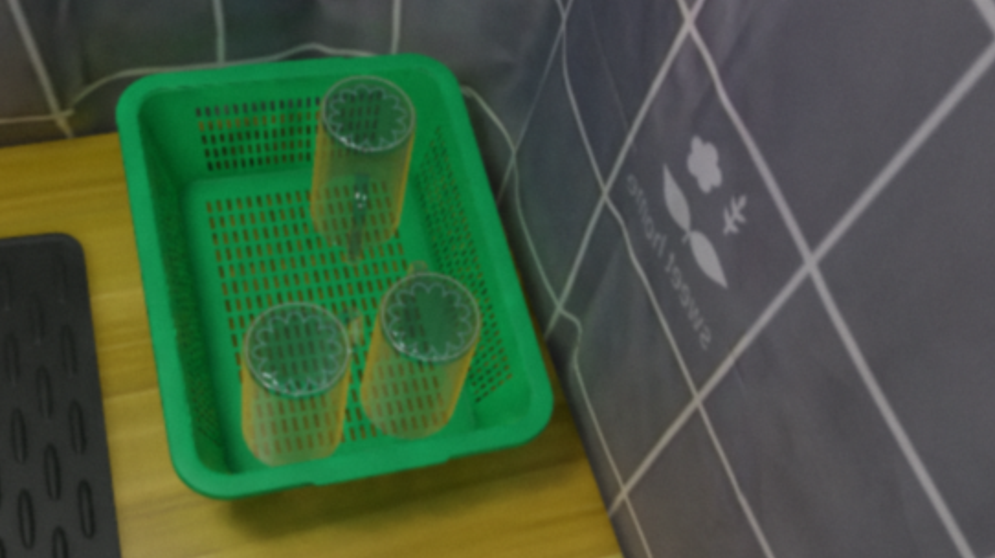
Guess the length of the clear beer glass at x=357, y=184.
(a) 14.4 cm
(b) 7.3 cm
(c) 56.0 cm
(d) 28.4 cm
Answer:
(a)
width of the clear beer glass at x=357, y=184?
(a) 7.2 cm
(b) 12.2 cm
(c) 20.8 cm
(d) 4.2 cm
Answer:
(a)
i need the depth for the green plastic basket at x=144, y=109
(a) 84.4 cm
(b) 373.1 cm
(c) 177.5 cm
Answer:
(a)
